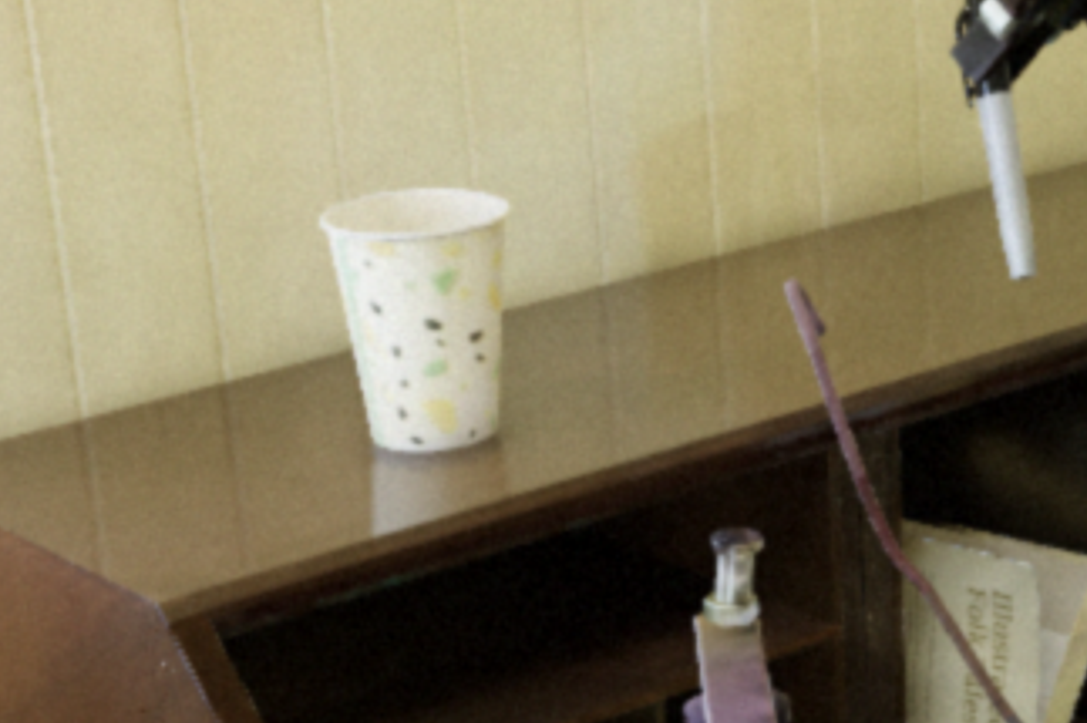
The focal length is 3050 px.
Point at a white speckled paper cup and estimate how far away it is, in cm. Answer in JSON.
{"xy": [445, 253], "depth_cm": 141.1}
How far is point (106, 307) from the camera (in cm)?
154.8
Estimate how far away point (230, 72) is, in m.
1.57
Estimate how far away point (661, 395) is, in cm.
151.8
